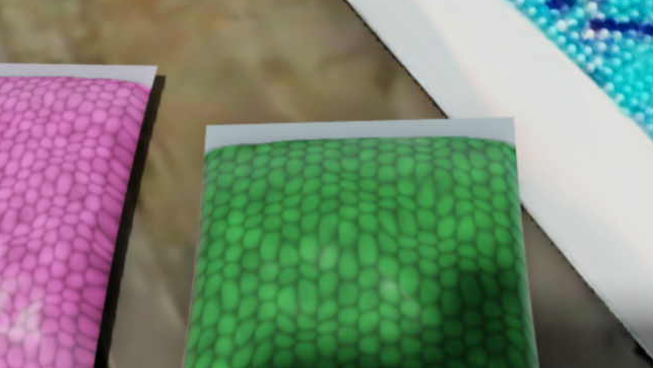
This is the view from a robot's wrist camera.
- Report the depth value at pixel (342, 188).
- 0.102 metres.
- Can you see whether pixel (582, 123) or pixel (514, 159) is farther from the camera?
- Pixel (582, 123).
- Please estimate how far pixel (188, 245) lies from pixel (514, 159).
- 0.065 metres.
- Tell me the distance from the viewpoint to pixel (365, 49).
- 0.167 metres.
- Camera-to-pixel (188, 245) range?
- 0.149 metres.
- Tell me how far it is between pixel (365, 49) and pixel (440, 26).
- 0.016 metres.
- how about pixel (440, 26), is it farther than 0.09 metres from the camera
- Yes.
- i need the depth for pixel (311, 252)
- 0.098 metres.
